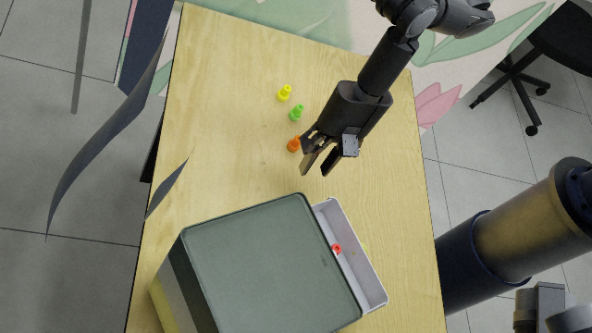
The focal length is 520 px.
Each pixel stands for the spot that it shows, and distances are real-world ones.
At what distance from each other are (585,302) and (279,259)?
2115mm

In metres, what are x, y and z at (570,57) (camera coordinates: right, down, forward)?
(1.231, -0.488, 2.342)

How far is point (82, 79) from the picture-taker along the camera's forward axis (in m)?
1.818

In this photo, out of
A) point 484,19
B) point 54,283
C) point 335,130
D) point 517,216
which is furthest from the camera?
point 54,283

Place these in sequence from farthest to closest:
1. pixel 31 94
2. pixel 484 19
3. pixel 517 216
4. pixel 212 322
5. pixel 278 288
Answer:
pixel 31 94, pixel 517 216, pixel 484 19, pixel 278 288, pixel 212 322

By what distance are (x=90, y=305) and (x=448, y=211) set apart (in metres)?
1.461

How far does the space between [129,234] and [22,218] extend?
0.303m

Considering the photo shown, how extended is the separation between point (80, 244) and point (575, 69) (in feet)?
7.234

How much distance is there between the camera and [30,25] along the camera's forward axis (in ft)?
6.023

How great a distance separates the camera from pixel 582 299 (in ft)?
7.572

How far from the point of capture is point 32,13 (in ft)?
6.117

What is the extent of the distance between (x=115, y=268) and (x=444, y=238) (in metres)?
0.954

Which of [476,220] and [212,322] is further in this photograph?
[476,220]

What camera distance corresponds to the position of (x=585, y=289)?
2344mm

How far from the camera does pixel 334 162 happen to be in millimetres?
886

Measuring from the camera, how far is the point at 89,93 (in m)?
1.800

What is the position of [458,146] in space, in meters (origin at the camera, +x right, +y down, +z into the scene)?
(0.768, -0.094, 2.468)

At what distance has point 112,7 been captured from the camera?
2.024m

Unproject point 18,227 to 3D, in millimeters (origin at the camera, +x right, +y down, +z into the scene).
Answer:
(-797, 174, 1497)

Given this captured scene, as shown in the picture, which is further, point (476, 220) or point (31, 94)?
point (31, 94)

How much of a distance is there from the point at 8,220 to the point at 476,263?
49.92 inches

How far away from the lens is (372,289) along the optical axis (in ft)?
2.858

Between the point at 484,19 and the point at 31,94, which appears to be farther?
the point at 31,94
